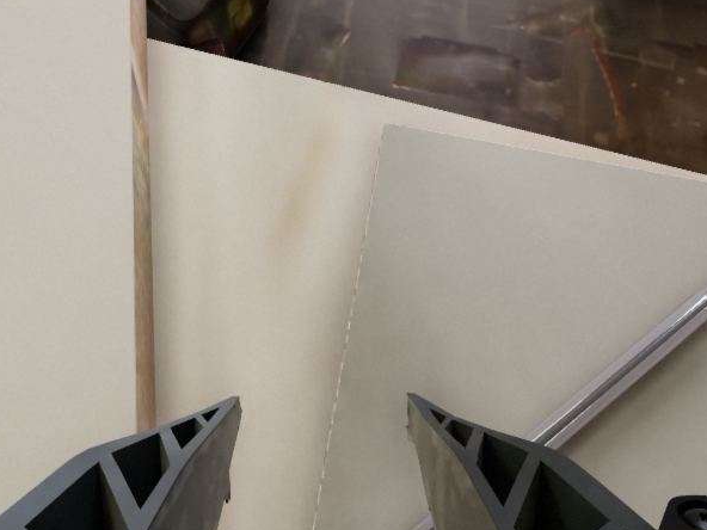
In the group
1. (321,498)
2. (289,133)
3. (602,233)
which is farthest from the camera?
(289,133)

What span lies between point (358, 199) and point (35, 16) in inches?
4.73

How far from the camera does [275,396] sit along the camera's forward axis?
16.5cm

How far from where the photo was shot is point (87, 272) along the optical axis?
153 mm

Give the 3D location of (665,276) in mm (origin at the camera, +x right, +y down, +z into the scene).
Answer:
(94, 3, 162)

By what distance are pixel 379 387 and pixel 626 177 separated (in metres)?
0.102

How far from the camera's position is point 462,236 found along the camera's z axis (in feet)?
0.531

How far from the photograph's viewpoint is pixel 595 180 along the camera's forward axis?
0.554ft

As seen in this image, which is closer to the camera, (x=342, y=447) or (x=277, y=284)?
(x=342, y=447)

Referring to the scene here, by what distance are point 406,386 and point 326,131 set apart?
92 millimetres

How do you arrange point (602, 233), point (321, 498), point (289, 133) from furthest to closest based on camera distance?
point (289, 133)
point (602, 233)
point (321, 498)

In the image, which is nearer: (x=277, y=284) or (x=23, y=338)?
(x=23, y=338)

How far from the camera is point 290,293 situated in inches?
6.82

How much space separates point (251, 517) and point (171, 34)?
17.2 cm

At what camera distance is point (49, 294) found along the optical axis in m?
0.151

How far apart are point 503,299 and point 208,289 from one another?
9.1cm

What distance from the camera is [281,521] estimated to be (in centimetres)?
15.7

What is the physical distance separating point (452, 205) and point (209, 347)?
0.285 feet

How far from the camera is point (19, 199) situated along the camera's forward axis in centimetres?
15.7

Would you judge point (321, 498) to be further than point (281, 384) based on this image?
No

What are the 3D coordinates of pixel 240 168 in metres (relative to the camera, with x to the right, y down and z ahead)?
(-0.038, -0.033, 0.183)

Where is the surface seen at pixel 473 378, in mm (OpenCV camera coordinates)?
(34, 32, 152)

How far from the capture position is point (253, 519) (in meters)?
0.157
